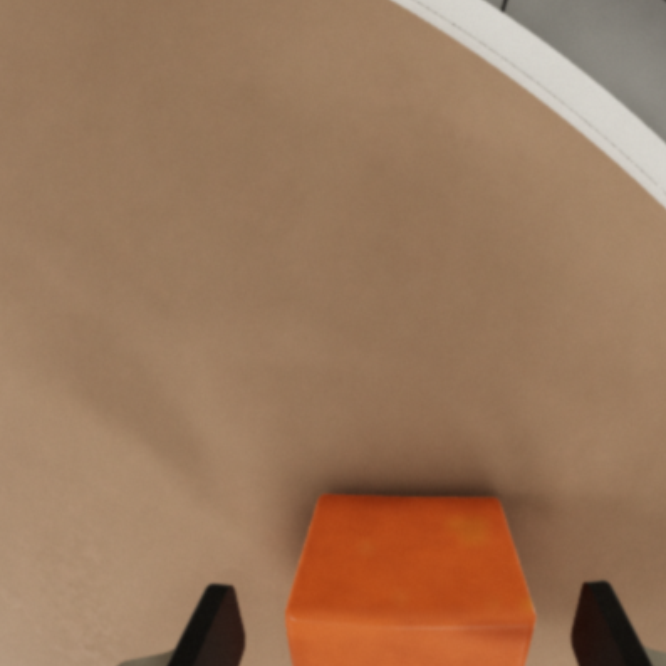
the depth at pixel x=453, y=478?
~13.1cm
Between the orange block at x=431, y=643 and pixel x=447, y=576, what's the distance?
~1.6cm
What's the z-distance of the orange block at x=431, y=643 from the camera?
~8.6cm
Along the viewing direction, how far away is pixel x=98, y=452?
~14.5cm
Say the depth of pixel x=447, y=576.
~9.7cm
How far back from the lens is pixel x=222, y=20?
~11.5cm
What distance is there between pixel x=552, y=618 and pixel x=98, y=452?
~15.2cm
